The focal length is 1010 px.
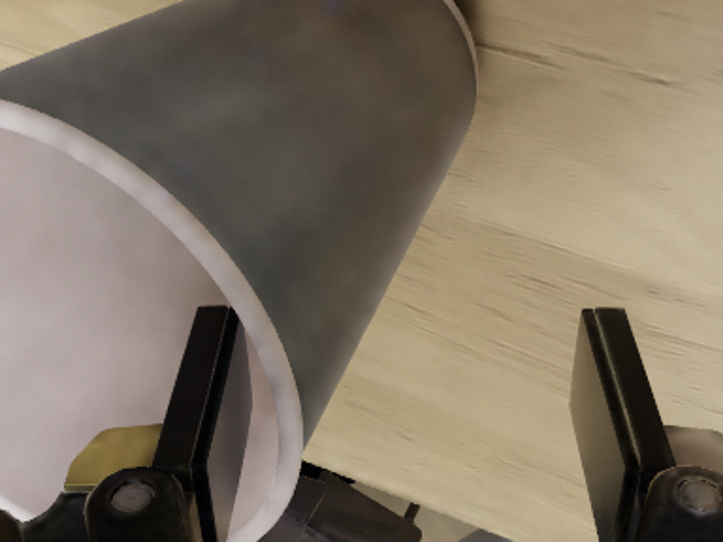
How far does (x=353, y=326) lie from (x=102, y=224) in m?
0.082

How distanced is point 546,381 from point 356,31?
0.140m

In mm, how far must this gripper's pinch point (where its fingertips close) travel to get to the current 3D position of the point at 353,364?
163

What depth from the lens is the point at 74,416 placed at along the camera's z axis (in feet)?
0.685

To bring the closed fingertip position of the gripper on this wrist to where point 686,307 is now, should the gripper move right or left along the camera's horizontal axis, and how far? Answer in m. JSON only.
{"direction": "right", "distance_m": 0.079}

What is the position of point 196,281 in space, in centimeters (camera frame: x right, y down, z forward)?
(-3.9, 0.2, 24.1)

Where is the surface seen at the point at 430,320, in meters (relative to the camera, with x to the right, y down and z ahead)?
(0.021, 0.015, 0.308)

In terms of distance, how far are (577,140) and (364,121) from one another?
8.9 centimetres

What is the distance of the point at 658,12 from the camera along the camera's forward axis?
0.232 metres

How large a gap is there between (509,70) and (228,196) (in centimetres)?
12.7

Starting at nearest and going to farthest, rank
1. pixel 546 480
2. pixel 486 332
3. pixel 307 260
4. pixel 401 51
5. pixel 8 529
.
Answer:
1. pixel 8 529
2. pixel 307 260
3. pixel 401 51
4. pixel 486 332
5. pixel 546 480

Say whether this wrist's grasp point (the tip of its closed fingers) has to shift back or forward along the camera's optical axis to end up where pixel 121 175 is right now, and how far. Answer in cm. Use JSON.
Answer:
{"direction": "back", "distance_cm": 3.3}

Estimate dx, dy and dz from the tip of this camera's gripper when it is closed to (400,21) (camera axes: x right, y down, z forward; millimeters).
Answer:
(0, -66, 50)

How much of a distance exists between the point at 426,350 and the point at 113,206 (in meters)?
0.119

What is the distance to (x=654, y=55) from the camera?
23.7cm

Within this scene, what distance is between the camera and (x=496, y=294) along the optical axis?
0.961ft

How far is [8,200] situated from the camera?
0.208 metres

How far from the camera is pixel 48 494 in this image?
0.196m

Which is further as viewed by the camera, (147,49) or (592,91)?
(592,91)

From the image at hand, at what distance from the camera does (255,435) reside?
7.86 inches

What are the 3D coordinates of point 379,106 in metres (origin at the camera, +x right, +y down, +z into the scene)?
(0.003, -0.032, 0.194)

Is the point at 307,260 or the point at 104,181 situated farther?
the point at 104,181

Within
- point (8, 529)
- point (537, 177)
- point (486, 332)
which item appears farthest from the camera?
point (486, 332)

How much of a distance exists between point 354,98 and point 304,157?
0.026 meters

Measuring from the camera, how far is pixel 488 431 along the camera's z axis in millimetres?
323

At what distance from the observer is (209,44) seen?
0.175m

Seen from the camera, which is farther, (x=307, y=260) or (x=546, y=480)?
(x=546, y=480)
